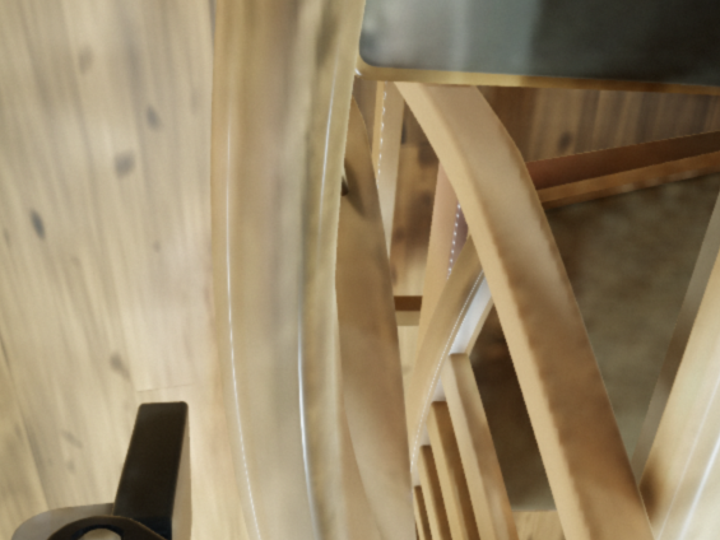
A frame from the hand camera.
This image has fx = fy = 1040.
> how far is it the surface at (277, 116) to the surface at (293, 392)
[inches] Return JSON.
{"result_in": 2.5}
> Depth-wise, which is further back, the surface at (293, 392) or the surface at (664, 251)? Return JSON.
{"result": "surface at (664, 251)"}
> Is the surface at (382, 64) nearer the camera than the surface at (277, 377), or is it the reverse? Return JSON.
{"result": "surface at (277, 377)"}
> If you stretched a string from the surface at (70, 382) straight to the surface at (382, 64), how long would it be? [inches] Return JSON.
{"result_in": 34.1}
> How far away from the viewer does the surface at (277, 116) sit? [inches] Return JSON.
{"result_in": 6.7}
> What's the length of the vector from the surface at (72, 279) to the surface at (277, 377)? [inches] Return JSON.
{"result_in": 44.1}
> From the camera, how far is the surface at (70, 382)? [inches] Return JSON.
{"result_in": 54.2}
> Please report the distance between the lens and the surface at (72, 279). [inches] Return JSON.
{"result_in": 50.1}
